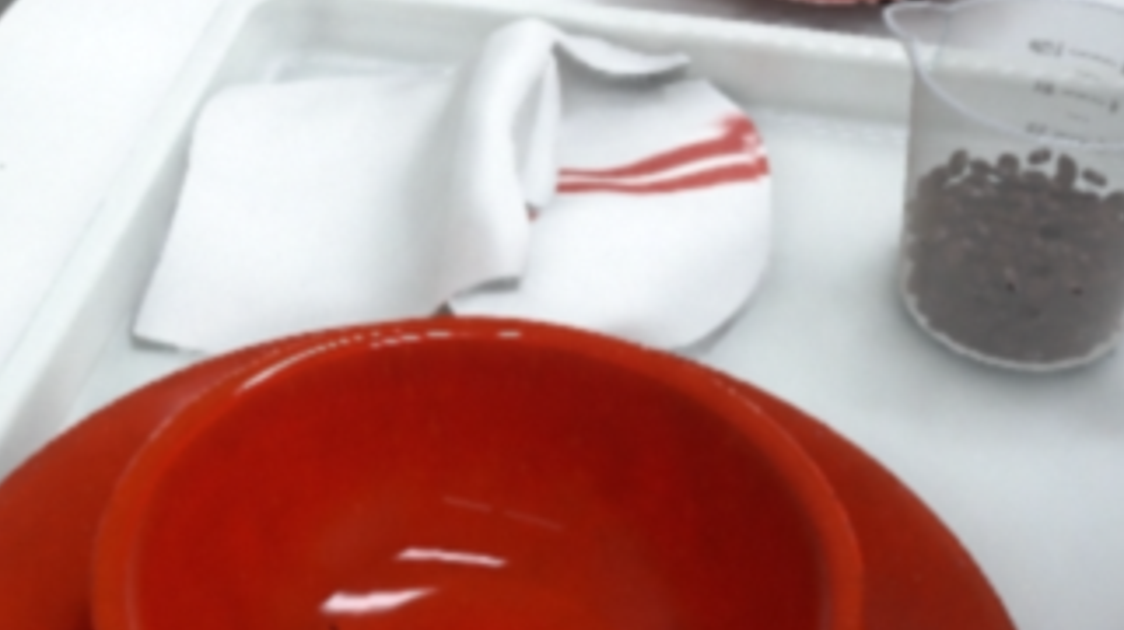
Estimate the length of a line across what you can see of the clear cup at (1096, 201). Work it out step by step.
Actual span ≈ 10.3 cm
Edges: (1094, 0), (1099, 356)
Span in pixels = √((1099 - 1094)² + (356 - 0)²) = 356 px
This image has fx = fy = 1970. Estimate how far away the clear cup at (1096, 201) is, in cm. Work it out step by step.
Distance from the camera = focal length × actual span / span in pixels = 1970 × 10.3 / 356 = 57.0 cm
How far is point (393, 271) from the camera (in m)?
0.566
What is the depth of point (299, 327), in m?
0.571
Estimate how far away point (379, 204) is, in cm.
59.5
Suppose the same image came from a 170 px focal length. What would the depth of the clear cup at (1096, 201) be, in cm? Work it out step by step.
Distance from the camera = focal length × actual span / span in pixels = 170 × 10.3 / 356 = 4.9 cm
